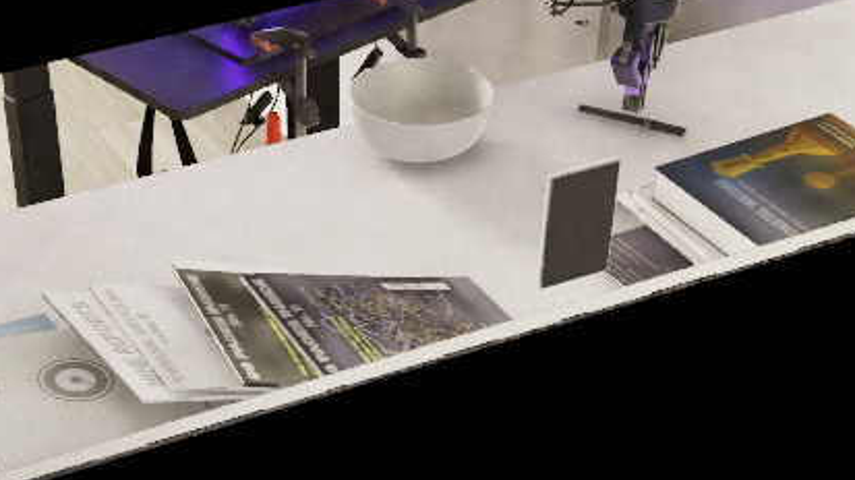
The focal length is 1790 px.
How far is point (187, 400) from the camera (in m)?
1.619
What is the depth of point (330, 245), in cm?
198.6
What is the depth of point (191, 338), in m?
1.710
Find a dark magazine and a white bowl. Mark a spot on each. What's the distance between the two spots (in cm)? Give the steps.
Dark magazine: pixel (247, 350), depth ≈ 167.6 cm
White bowl: pixel (431, 116), depth ≈ 219.4 cm
Difference in the image plane ≈ 39.8 cm
Depth difference = 219.4 - 167.6 = 51.8 cm
Total distance = √(difference in the image plane² + depth difference²) = √(39.8² + 51.8²) = 65.3 cm
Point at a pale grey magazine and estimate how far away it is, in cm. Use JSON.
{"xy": [112, 352], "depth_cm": 165.6}
